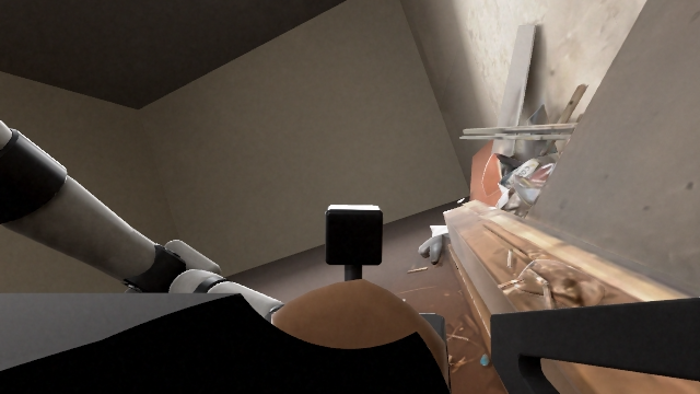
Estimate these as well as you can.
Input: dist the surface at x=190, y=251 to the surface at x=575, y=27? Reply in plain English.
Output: The surface at x=190, y=251 and the surface at x=575, y=27 are 1.437 m apart.
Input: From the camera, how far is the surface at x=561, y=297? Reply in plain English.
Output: The surface at x=561, y=297 has a depth from the camera of 0.261 m.
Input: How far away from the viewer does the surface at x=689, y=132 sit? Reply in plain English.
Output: Relative to the camera, the surface at x=689, y=132 sits at a depth of 0.432 m.
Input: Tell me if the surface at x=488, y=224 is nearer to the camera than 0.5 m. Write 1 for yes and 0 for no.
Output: 0
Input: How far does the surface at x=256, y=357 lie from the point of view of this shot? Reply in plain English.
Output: The camera is separated from the surface at x=256, y=357 by 0.016 m.
